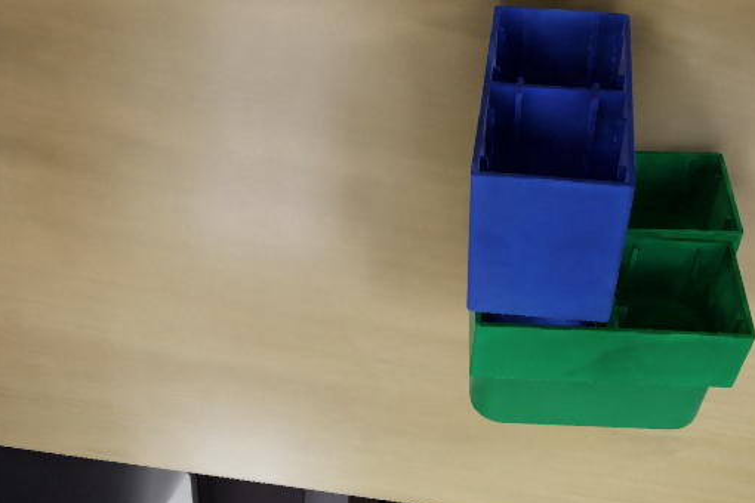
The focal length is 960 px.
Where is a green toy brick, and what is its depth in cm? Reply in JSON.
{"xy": [687, 345], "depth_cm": 21.6}
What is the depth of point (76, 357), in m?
0.309
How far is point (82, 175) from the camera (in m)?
0.260
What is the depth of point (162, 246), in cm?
27.7
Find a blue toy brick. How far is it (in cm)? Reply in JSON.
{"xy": [558, 269], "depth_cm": 19.8}
